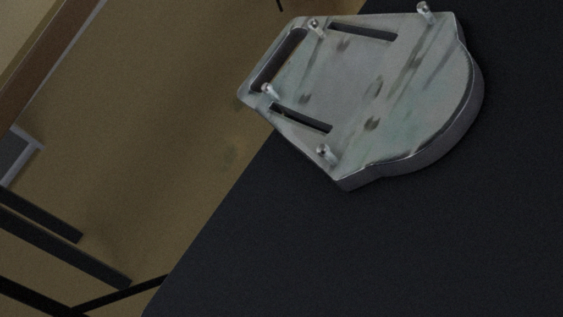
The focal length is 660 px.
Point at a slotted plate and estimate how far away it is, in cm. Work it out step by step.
Location: (405, 64)
Edges: (307, 157), (434, 12)
Apparent size = √((434 - 307)² + (157 - 12)²) = 193 px
Physical size ≈ 17.5 cm
Depth = focal length · physical size / apparent size = 660 · 17.5 / 193 = 59.8 cm
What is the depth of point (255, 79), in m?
0.736
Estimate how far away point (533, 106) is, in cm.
52.4
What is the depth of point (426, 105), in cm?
56.1
